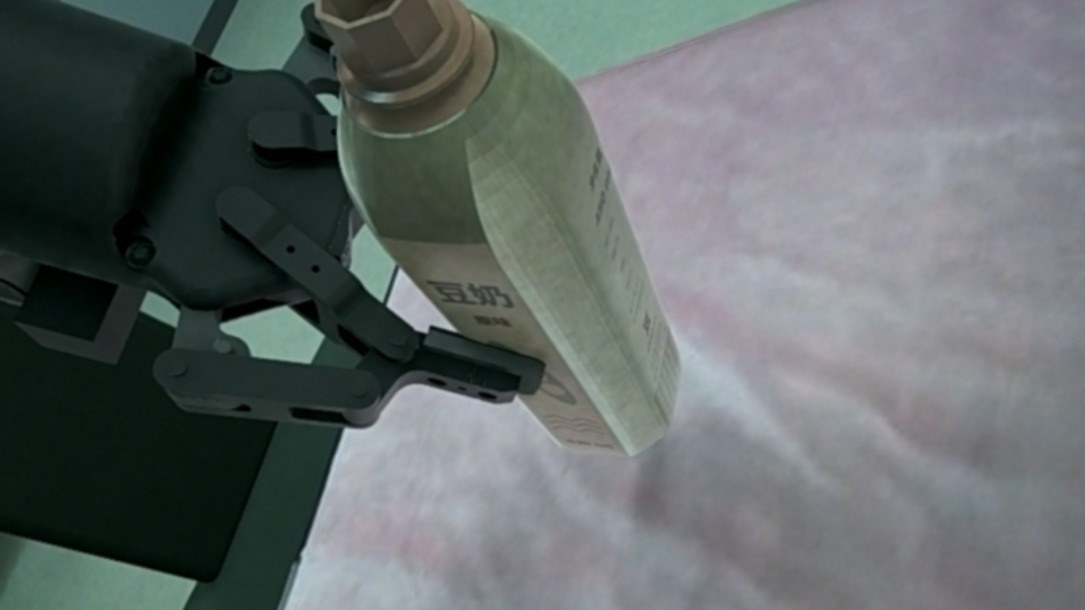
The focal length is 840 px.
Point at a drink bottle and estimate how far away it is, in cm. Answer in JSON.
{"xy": [434, 108], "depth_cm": 18.0}
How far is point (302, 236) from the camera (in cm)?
24.4
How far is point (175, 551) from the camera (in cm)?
107.3
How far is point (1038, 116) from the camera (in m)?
0.36
